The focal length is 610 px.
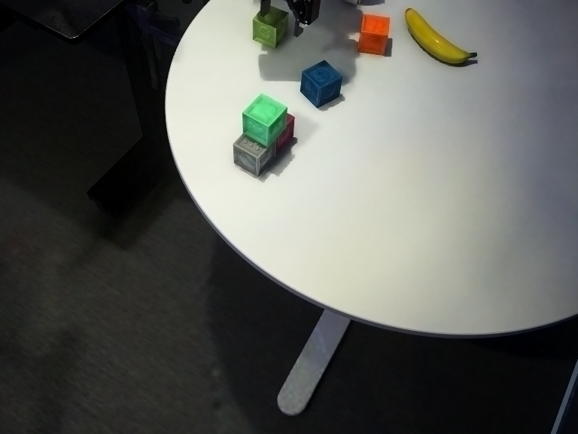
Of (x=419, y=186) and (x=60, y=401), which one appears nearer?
(x=419, y=186)

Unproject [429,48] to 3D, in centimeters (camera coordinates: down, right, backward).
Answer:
(-34.0, 28.3, -122.3)

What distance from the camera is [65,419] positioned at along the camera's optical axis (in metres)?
1.54

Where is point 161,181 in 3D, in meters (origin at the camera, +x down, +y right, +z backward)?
(-0.112, -0.409, -1.945)

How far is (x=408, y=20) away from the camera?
1261mm

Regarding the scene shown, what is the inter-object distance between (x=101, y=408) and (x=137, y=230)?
53.2 cm

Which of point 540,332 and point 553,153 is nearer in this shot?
point 553,153

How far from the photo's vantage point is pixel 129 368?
5.305ft

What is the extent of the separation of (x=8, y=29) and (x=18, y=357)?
4.328ft

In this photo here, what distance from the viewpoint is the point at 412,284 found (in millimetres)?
961

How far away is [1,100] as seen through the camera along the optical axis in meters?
2.10

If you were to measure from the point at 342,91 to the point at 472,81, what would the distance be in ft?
0.87

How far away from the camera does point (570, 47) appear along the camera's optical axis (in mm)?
1272

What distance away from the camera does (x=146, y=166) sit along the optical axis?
6.482 feet

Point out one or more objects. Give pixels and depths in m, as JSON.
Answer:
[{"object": "dark blue block", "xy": [314, 77], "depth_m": 1.122}, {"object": "yellow banana", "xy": [440, 45], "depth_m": 1.208}, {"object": "light green block", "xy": [272, 37], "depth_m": 1.213}, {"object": "gray block", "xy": [244, 150], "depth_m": 1.020}, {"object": "orange block", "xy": [375, 34], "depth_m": 1.189}]

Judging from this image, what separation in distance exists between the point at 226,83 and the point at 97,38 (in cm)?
132.6

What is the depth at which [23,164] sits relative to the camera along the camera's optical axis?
1.96m

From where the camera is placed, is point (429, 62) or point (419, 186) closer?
point (419, 186)
